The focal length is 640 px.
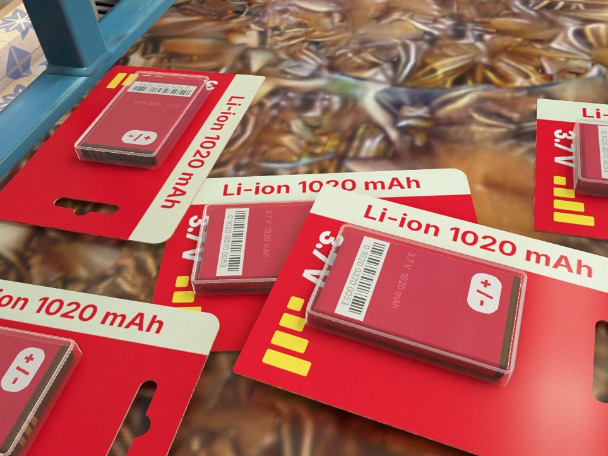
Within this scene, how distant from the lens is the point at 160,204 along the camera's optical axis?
23.8 cm

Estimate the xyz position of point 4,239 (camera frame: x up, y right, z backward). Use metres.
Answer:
(-0.004, -0.111, -0.235)

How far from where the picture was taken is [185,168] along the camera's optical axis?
0.252m

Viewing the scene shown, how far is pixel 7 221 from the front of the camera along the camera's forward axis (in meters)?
0.242

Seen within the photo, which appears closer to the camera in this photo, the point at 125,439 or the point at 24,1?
the point at 125,439

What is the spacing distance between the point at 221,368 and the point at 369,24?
0.693 feet

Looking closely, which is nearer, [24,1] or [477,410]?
[477,410]

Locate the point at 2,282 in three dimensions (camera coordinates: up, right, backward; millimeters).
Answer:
(-19, -103, -217)

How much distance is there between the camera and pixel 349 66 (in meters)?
0.303

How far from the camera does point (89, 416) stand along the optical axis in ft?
0.584

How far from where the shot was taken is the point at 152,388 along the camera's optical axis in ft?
0.611

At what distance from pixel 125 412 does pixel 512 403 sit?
106 millimetres

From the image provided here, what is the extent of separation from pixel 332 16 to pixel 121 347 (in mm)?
220

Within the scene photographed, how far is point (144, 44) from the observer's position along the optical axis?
1.087ft

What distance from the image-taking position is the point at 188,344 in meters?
0.192

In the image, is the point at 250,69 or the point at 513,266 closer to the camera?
the point at 513,266

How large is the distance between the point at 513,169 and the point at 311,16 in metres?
0.153
